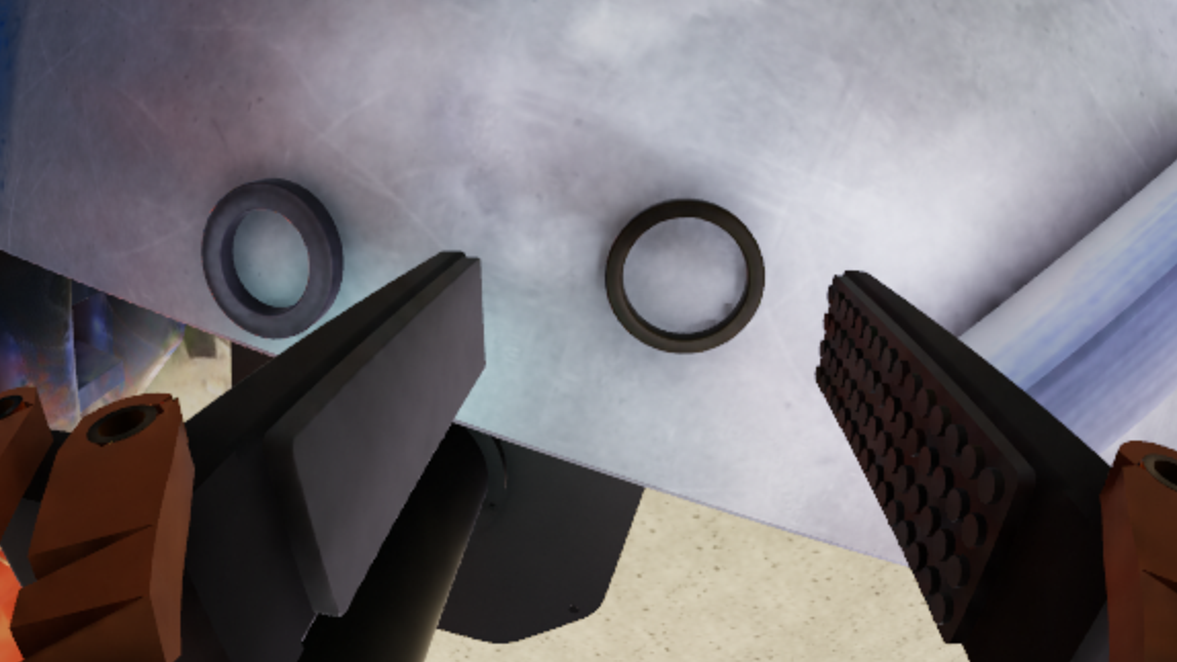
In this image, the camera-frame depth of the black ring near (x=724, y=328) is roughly 14.3 centimetres.
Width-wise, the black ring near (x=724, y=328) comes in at 3.6 centimetres.
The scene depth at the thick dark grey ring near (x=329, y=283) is 13.8 centimetres.
